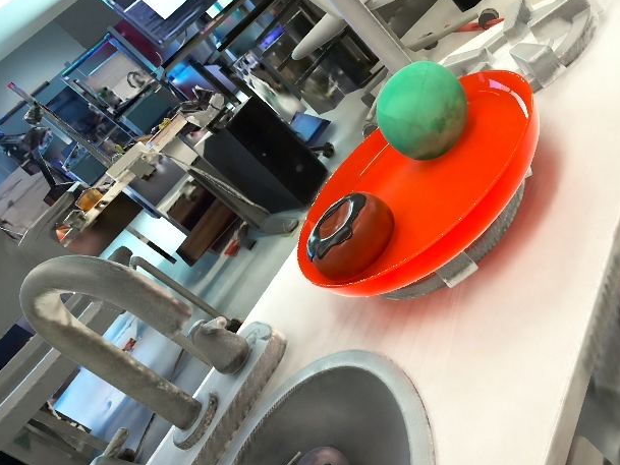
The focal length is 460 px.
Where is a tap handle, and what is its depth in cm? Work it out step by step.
Position in the image: (228, 345)
Edges: (198, 320), (241, 366)
Apparent size = √((241 - 198)² + (366 - 320)²) = 63 px
Physical size ≈ 4.5 cm
Distance = focal length · physical size / apparent size = 460 · 4.5 / 63 = 32.9 cm
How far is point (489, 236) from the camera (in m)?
0.252
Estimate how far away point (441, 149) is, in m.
0.295
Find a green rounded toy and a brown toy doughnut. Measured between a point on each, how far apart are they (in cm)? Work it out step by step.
Green rounded toy: pixel (410, 116), depth ≈ 28.3 cm
Brown toy doughnut: pixel (357, 235), depth ≈ 26.2 cm
Offset across the image ≈ 7.8 cm
Depth offset = 28.3 - 26.2 = 2.1 cm
Total distance = √(offset across the image² + depth offset²) = √(7.8² + 2.1²) = 8.1 cm
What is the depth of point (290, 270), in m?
0.420
